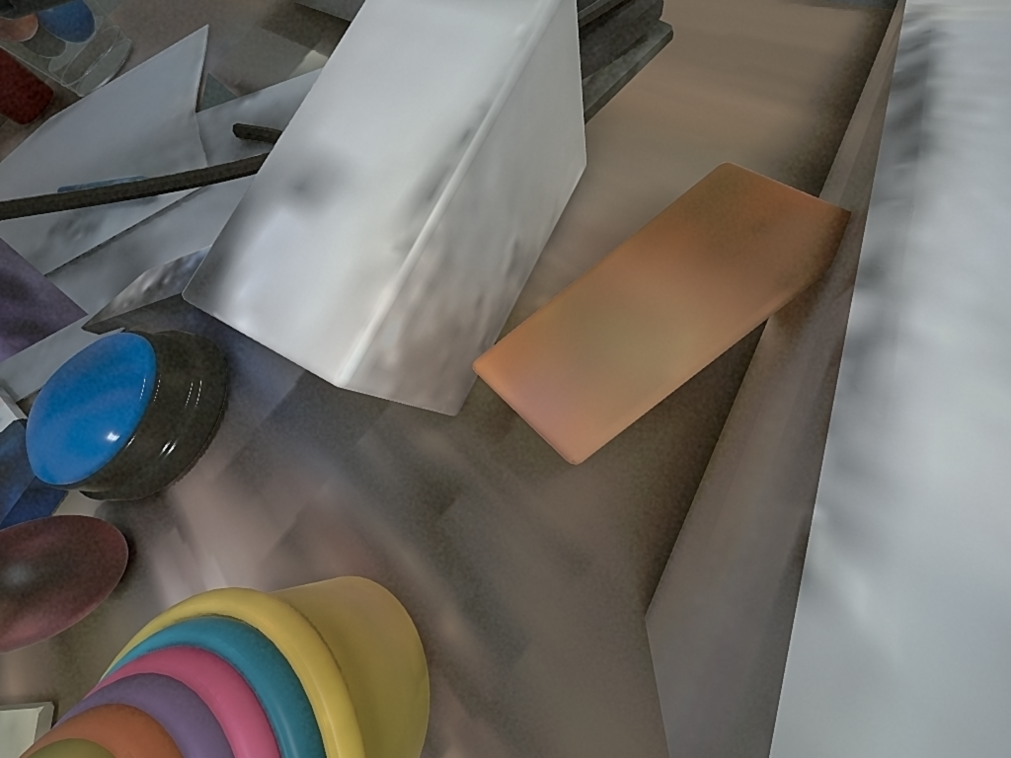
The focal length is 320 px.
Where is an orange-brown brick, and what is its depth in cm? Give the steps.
Pixel: (649, 287)
Endpoints: (523, 418), (805, 192)
Apparent size = √((805 - 523)² + (418 - 192)²) = 361 px
Actual size ≈ 8.6 cm
Distance = focal length · actual size / apparent size = 320 · 8.6 / 361 = 7.6 cm
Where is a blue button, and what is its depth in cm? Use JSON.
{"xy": [103, 404], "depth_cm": 13.0}
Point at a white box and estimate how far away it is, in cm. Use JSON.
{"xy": [408, 103], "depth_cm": 8.4}
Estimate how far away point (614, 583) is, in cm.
9.8
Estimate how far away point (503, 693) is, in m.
0.10
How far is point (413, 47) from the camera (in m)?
0.09
